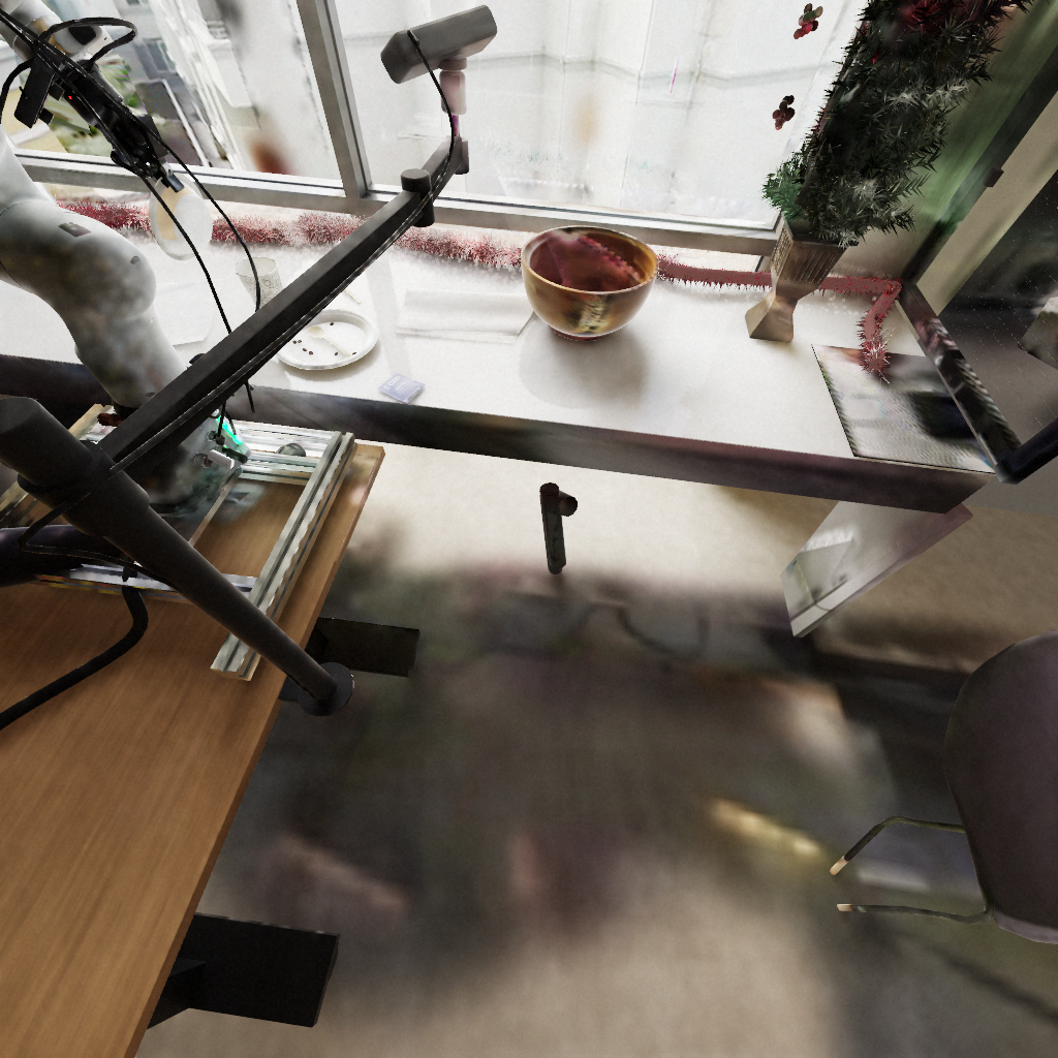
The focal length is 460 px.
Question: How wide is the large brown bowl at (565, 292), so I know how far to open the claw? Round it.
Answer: roughly 27 centimeters

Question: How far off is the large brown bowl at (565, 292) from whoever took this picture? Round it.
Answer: Looks like 92 centimeters.

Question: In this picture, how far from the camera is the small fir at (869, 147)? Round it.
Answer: Looks like 77 centimeters.

